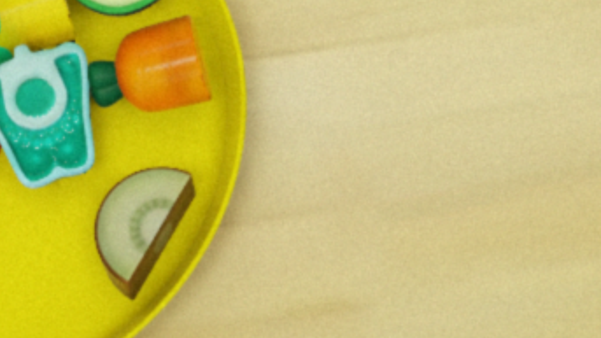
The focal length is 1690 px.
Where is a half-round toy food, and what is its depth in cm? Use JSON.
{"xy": [141, 239], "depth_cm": 64.3}
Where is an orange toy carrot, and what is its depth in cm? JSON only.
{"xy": [156, 72], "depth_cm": 66.5}
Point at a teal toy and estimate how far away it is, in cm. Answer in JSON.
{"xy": [34, 104], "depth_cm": 67.7}
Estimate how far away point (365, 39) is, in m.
0.701
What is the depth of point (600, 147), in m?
0.667
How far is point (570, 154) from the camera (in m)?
0.667
